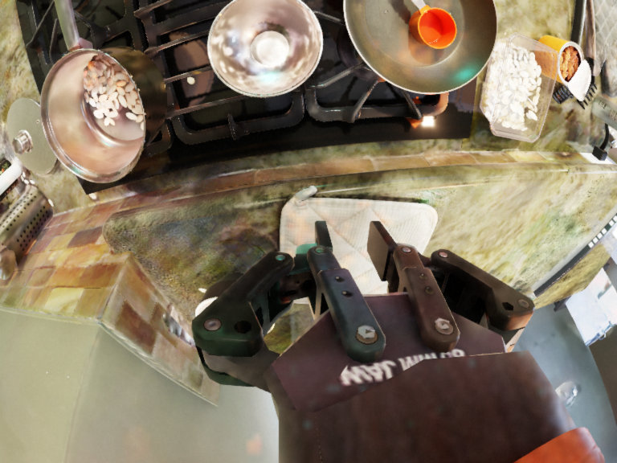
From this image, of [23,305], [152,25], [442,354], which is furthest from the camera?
[23,305]

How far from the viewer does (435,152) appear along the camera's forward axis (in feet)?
1.477

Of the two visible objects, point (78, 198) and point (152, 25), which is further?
point (78, 198)

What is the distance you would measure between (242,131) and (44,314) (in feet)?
1.474

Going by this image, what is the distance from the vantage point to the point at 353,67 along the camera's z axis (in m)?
0.305

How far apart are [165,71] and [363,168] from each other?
34.9cm

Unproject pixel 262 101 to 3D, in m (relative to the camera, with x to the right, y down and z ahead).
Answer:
(-0.071, -0.199, 0.382)

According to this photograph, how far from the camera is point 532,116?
33.9 cm

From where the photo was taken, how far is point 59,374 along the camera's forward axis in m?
0.216

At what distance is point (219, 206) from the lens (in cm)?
31.3

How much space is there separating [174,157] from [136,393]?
1.320 ft

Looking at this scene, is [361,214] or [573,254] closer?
[361,214]

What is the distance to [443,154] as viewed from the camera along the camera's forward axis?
0.445 m

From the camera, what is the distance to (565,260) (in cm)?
43.8

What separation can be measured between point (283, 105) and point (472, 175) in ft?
0.953

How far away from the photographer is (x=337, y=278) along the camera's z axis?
9.7cm

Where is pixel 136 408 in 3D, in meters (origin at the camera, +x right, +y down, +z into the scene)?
(-0.263, 0.271, 0.296)
